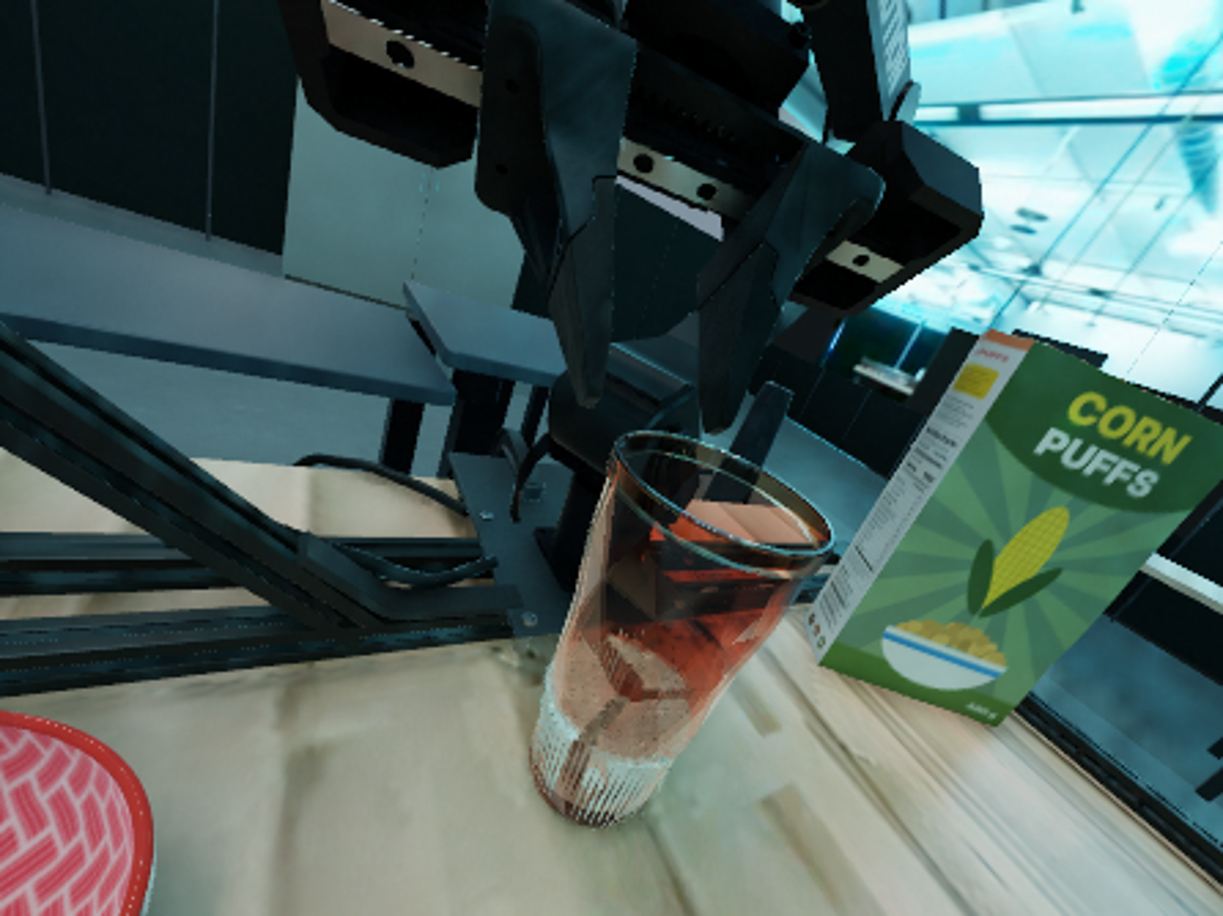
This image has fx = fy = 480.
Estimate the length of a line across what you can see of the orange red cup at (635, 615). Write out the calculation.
Real size ≈ 16.5 cm
Endpoints: (529, 760), (748, 463)
Size in the image = √((748 - 529)² + (760 - 463)²) = 369 px
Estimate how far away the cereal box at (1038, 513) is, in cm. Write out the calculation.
Real size ≈ 26.6 cm
Endpoints: (920, 701), (1124, 378)
Size in the image = √((1124 - 920)² + (701 - 378)²) = 382 px
Distance from the camera = focal length · real size / size in the image = 480 · 26.6 / 382 = 33.4 cm
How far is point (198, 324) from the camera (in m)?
0.625
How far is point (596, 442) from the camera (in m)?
0.255
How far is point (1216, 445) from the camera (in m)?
0.302
